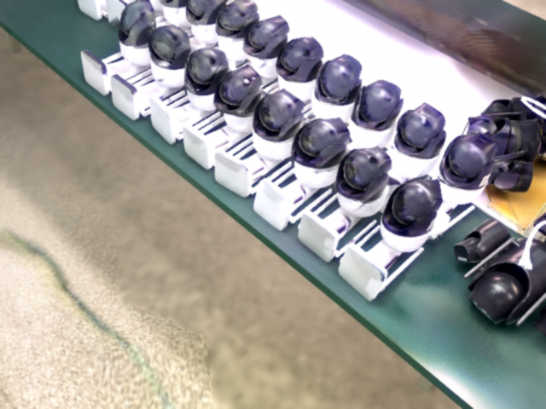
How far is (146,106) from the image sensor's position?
3.930 feet

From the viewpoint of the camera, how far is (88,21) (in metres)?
1.409

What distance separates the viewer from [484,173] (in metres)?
1.001

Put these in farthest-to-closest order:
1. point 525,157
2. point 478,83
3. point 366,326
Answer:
point 478,83
point 525,157
point 366,326

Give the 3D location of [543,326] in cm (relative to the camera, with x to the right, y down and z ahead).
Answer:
(42.9, 19.4, 87.3)

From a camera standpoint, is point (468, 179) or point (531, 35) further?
point (531, 35)

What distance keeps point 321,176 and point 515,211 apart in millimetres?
408

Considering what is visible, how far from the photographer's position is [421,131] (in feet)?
3.401

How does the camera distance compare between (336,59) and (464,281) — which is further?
(336,59)

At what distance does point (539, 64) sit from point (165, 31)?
99.2 cm

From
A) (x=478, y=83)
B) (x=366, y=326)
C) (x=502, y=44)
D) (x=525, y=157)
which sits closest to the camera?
(x=366, y=326)

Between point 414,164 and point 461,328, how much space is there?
12.71 inches

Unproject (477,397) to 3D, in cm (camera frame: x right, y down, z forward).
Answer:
(31.4, 29.7, 84.3)

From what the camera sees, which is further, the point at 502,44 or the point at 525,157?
the point at 502,44

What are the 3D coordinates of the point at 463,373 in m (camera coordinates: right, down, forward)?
(0.301, 0.267, 0.867)

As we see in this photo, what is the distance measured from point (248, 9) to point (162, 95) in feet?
0.910

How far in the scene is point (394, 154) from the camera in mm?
1076

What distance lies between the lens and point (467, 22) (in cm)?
157.9

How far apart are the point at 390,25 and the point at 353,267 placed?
87.9 centimetres

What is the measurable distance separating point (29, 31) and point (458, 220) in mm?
1106

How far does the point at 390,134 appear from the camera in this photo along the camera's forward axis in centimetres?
111.2

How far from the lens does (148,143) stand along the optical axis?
114.2 centimetres

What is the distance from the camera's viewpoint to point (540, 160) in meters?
1.179
